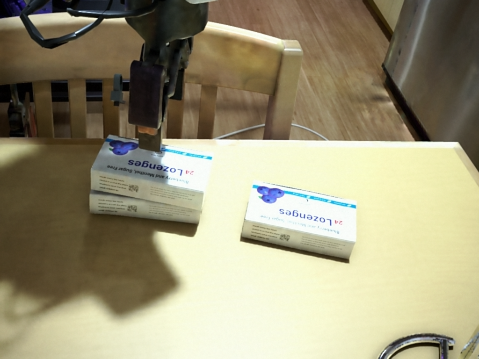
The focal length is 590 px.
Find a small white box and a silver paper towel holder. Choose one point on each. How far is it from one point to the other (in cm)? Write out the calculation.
Small white box: pixel (165, 181), depth ≈ 61.8 cm
Silver paper towel holder: pixel (402, 342), depth ≈ 56.6 cm
Offset in the image plane ≈ 27.9 cm
Depth offset = 61.8 − 56.6 = 5.2 cm
Straight-line distance = √(offset in the image plane² + depth offset²) = √(27.9² + 5.2²) = 28.4 cm
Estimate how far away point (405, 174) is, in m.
0.778
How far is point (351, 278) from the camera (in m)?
0.630
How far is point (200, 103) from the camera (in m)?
0.847
